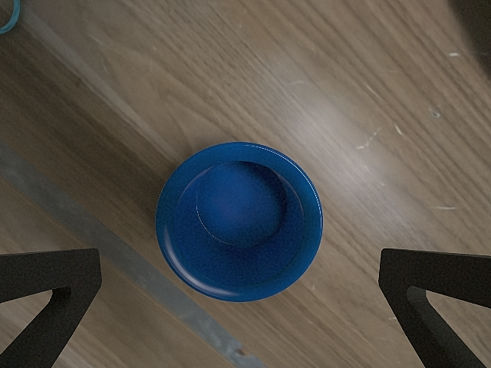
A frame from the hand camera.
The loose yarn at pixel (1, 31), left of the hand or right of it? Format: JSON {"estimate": "left"}
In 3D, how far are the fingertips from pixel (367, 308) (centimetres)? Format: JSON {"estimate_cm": 14.4}
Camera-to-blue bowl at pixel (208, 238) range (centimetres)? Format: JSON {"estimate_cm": 15.9}
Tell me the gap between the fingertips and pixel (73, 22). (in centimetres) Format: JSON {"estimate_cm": 17.0}
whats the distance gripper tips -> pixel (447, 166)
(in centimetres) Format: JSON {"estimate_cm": 15.9}
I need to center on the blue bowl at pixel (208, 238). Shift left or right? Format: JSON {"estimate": "left"}
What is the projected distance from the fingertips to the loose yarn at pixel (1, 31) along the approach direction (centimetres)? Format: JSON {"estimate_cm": 7.3}
